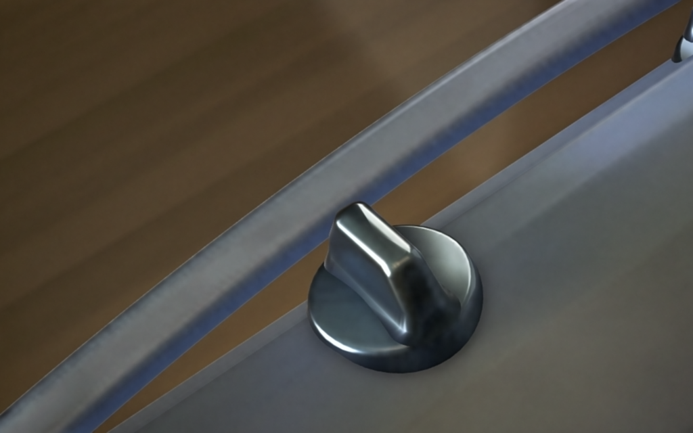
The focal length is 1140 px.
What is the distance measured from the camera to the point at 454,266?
283 mm

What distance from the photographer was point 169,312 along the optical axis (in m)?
0.353

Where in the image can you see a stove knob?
(434, 287)

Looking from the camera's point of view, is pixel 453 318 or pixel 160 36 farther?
pixel 160 36

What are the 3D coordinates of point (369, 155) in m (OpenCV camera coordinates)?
(0.008, -0.020, 0.378)

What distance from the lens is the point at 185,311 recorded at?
1.159ft

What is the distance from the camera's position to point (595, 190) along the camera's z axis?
0.295 metres

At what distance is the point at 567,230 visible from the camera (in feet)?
0.950

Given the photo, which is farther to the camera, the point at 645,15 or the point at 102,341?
the point at 645,15

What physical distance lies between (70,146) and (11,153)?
0.069 metres

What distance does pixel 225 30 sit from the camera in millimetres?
1428

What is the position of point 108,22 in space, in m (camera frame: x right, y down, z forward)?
(-0.299, -0.244, 1.431)

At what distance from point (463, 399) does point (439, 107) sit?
14.3cm

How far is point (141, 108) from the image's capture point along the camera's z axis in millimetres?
1377

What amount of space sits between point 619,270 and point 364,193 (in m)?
0.112

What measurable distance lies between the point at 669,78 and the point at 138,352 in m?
0.176

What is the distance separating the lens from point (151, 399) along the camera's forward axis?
1.219m

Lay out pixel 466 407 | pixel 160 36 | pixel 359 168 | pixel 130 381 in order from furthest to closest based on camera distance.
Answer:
pixel 160 36 → pixel 359 168 → pixel 130 381 → pixel 466 407
